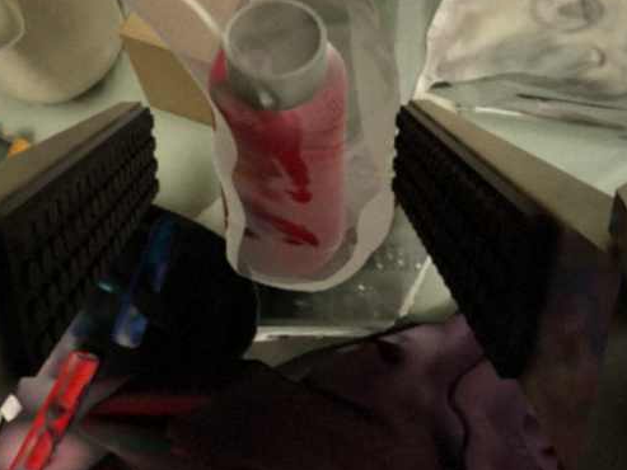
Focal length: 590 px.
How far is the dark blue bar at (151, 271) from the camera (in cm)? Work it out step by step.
Physical span: about 5.0 cm
Opposite edges: (123, 345), (171, 221)
Span in the image = sqrt((171 - 123)^2 + (345 - 221)^2) = 133 px
Depth = focal length * physical span / span in the image = 590 * 5.0 / 133 = 22.2 cm
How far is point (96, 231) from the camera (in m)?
0.089
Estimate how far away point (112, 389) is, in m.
0.249
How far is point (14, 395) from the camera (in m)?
0.239
